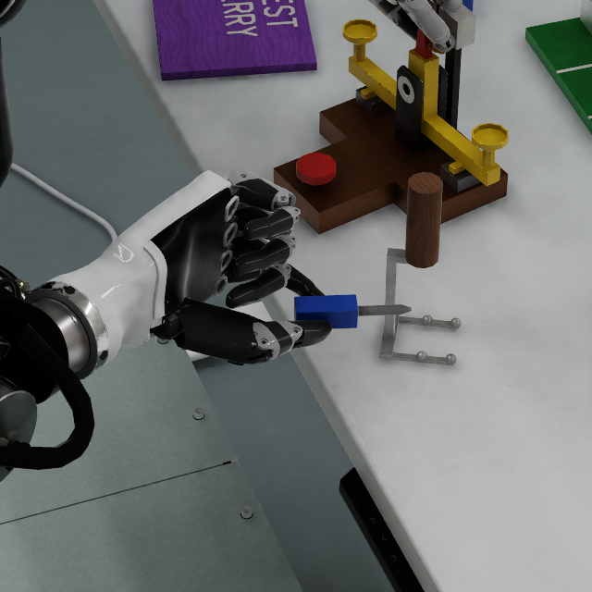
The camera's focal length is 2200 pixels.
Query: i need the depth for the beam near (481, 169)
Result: 1.43 m from the camera.
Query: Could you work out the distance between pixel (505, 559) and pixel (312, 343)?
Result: 0.17 m
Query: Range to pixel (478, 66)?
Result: Roughly 1.59 m from the viewpoint.
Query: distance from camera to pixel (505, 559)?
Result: About 1.24 m from the camera.
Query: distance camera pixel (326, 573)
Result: 2.14 m from the camera.
